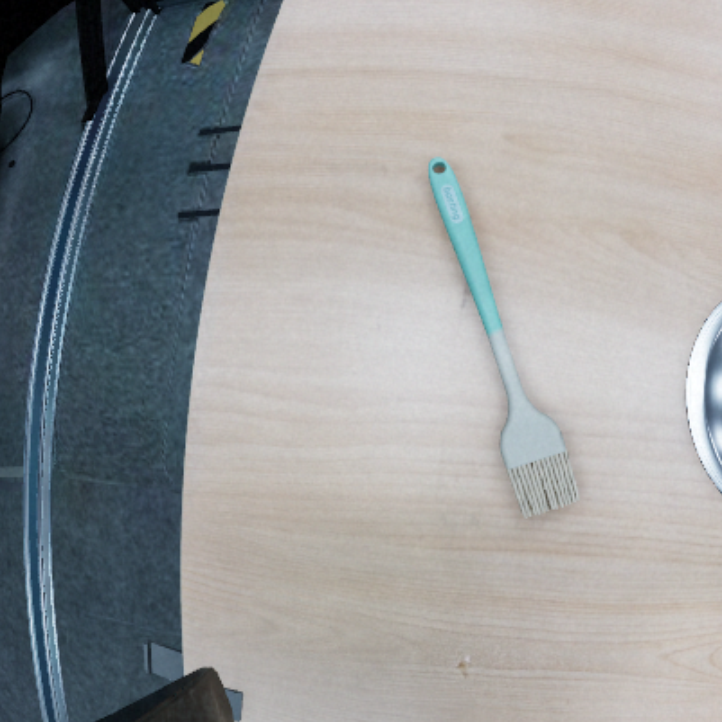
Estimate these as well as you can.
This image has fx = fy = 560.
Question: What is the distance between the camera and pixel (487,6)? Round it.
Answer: 32 cm

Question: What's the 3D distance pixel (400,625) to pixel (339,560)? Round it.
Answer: 5 cm

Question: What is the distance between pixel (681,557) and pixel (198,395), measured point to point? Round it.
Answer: 28 cm

